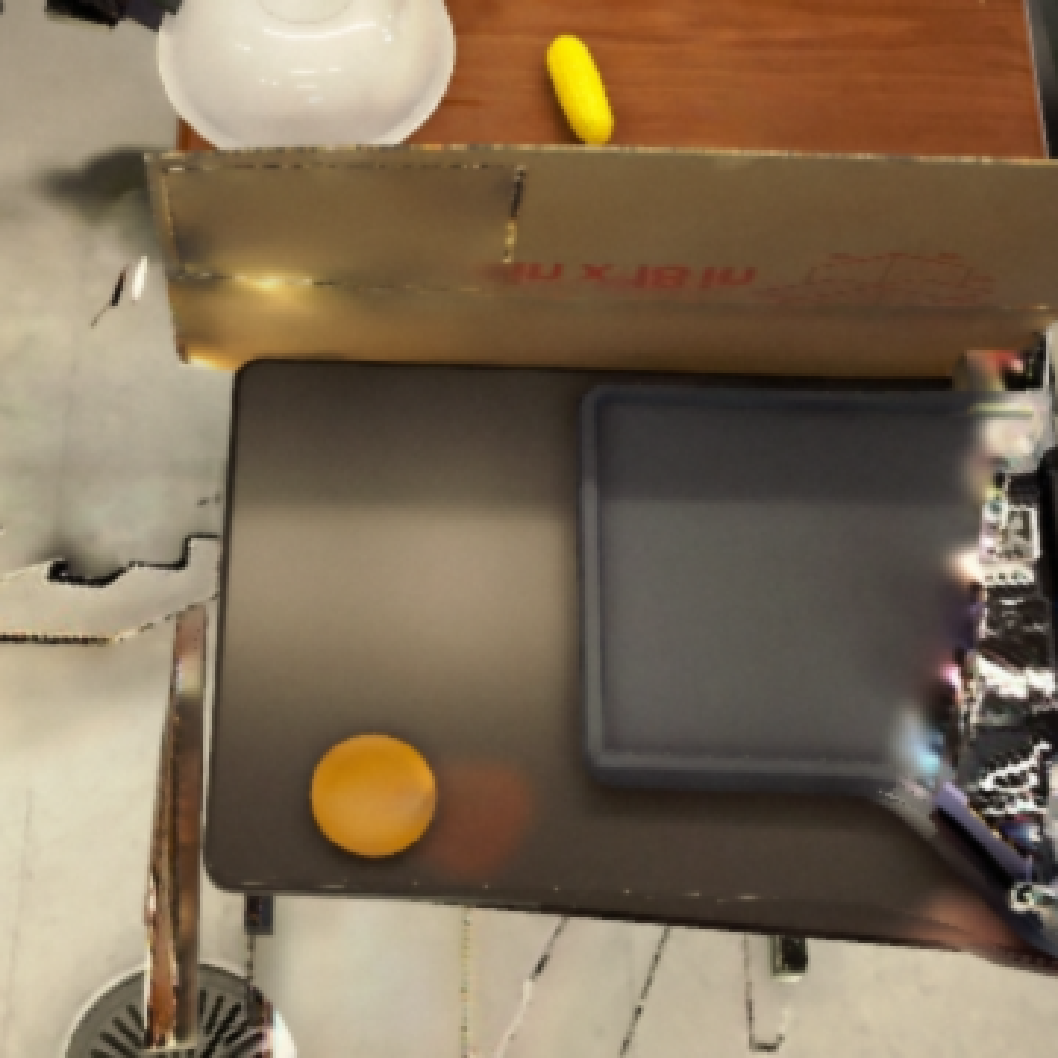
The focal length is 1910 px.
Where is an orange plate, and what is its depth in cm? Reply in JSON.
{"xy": [360, 815], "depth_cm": 121.6}
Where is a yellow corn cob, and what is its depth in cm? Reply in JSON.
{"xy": [592, 121], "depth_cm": 128.9}
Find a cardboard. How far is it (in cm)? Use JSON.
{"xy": [301, 245], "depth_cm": 121.7}
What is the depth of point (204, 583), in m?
2.016
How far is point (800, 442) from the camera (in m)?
1.307
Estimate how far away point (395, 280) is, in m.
1.260
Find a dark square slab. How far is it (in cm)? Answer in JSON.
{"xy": [833, 630], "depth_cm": 125.0}
